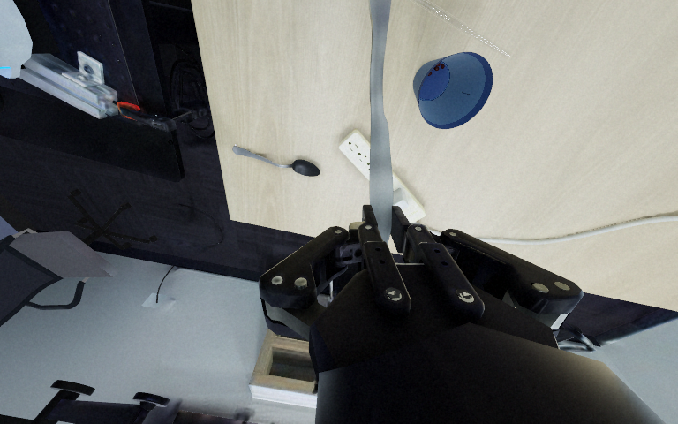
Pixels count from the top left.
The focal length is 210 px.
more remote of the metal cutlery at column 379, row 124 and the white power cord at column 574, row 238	the white power cord
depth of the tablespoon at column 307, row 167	47 cm
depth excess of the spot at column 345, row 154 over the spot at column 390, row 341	36 cm
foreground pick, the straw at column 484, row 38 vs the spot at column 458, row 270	the spot at column 458, row 270
